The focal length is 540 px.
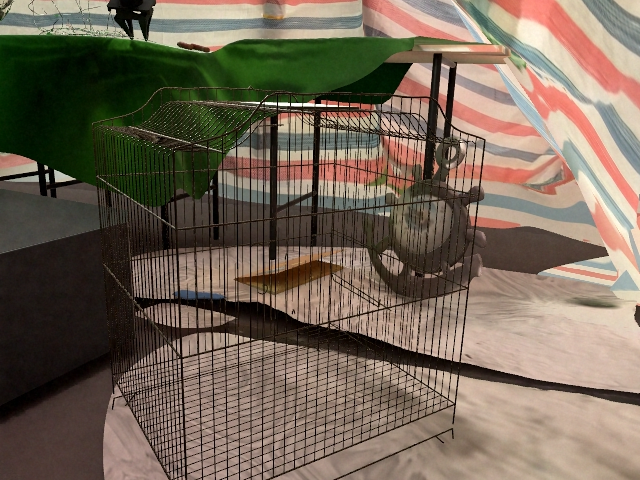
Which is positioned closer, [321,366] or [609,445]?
[609,445]

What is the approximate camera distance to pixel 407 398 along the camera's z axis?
818 millimetres

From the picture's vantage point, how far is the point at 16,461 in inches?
26.49

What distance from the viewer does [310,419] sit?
0.758m

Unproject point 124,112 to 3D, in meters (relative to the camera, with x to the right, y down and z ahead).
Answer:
(-0.441, -0.288, 1.223)

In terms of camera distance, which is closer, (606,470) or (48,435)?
(606,470)

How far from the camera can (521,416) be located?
2.566 ft

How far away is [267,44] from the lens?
1174 millimetres

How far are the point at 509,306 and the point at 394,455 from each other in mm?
604

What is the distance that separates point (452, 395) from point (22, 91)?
3.946 feet

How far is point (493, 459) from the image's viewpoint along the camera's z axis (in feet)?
2.256

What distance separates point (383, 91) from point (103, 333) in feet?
3.381

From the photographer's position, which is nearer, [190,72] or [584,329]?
[584,329]

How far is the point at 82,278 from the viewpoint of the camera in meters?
0.821

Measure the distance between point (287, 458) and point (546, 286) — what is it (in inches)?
35.14

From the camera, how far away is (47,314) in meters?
0.776

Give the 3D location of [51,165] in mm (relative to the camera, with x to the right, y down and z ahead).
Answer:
(-630, -175, 1270)
